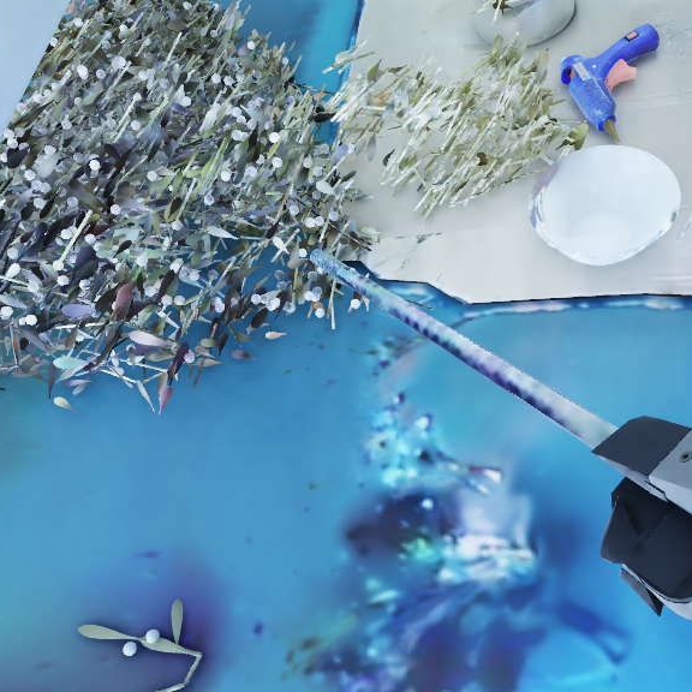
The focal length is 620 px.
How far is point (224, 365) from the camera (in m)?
0.627
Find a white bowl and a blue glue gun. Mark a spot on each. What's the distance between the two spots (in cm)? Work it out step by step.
White bowl: pixel (619, 188), depth ≈ 55.9 cm
Blue glue gun: pixel (601, 70), depth ≈ 62.7 cm
Difference across the image ≈ 13.6 cm
Depth difference = 62.7 - 55.9 = 6.8 cm
Straight-line distance = sqrt(difference across the image^2 + depth difference^2) = sqrt(13.6^2 + 6.8^2) = 15.2 cm
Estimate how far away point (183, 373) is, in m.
0.638
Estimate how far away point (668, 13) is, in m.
0.668
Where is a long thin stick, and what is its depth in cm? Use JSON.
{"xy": [594, 429], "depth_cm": 22.8}
